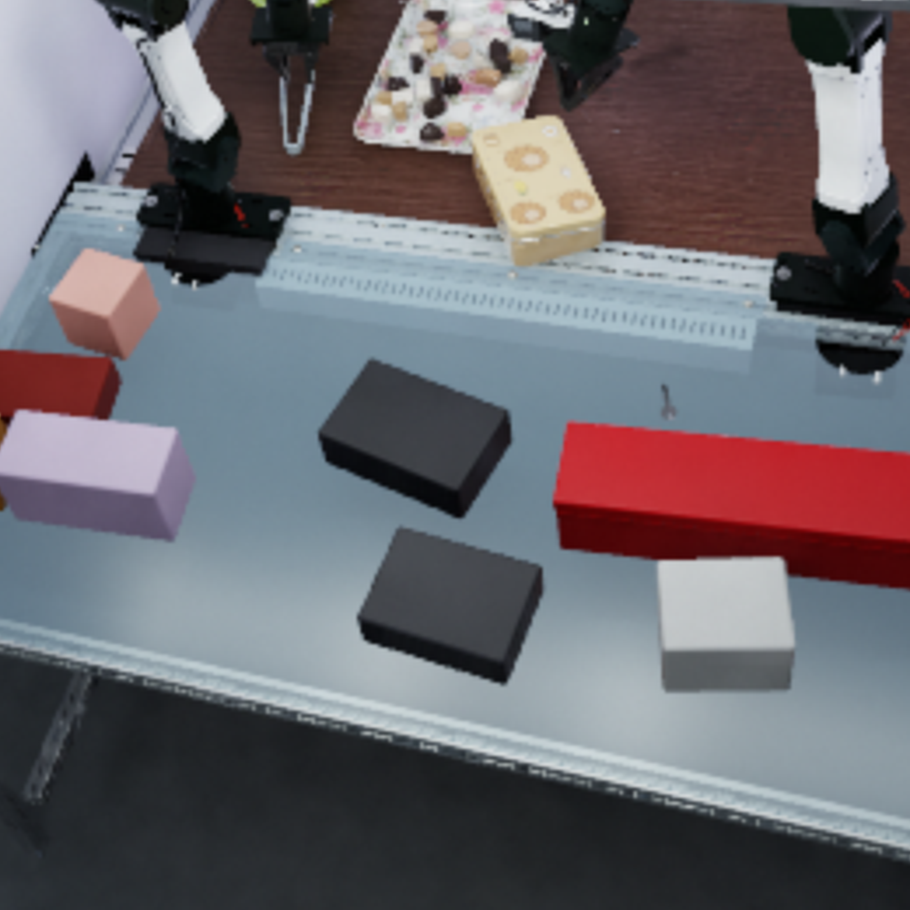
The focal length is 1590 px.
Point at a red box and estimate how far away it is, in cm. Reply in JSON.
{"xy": [617, 502], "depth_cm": 159.5}
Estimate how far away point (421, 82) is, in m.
2.154
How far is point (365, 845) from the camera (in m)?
2.320
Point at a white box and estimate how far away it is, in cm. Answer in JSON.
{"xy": [712, 624], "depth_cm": 149.9}
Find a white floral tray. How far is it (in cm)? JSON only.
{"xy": [463, 8], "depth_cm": 225.0}
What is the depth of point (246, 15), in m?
2.340
